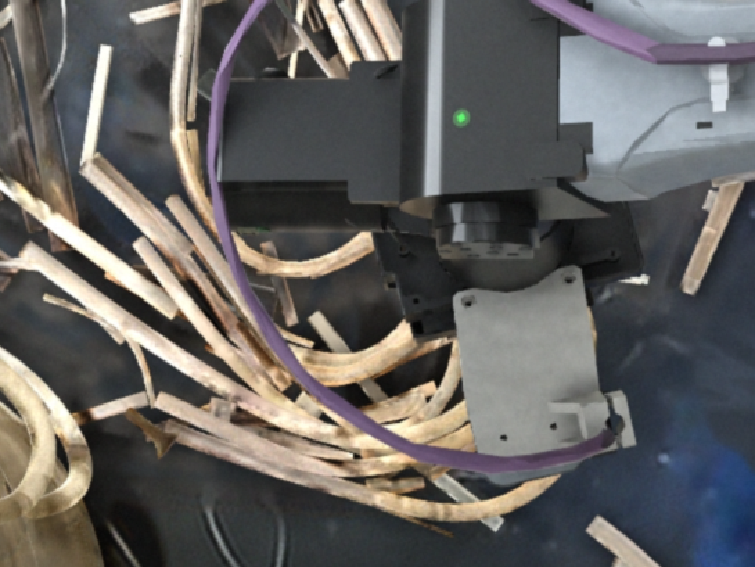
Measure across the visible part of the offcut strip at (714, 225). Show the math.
Real size ≈ 5.6 cm
Edge pixels: (686, 292), (732, 184)
Size in pixels = sqrt((732 - 686)^2 + (292 - 184)^2) = 117 px
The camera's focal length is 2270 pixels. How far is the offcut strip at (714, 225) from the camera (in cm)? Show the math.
Depth = focal length * real size / size in pixels = 2270 * 5.6 / 117 = 108.6 cm
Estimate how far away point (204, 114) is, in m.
1.105
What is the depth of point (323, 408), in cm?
103.5
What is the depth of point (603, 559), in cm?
106.3
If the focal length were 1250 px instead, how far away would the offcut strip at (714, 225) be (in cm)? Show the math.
Depth = focal length * real size / size in pixels = 1250 * 5.6 / 117 = 59.8 cm
